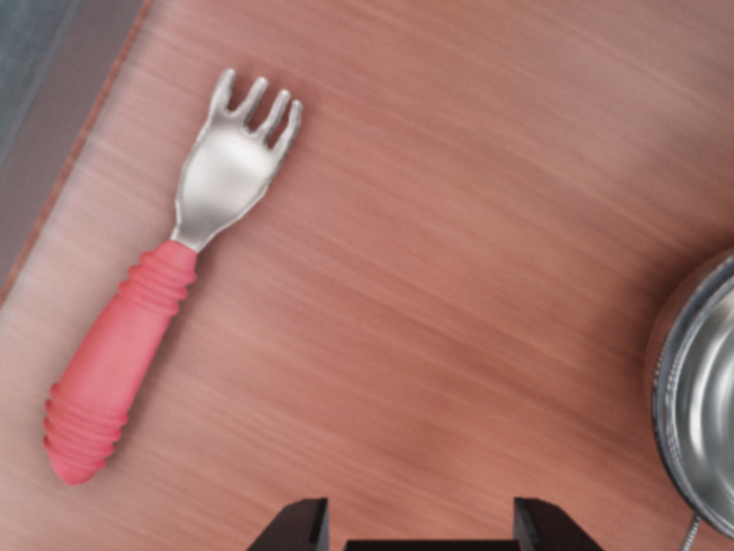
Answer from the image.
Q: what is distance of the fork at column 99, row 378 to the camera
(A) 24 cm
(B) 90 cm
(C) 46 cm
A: (A)
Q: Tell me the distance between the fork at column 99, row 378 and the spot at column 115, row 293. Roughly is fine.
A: 3 cm.
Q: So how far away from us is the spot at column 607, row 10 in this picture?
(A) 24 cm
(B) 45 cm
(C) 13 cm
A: (A)
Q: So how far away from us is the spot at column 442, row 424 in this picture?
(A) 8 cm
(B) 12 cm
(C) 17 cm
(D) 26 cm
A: (D)
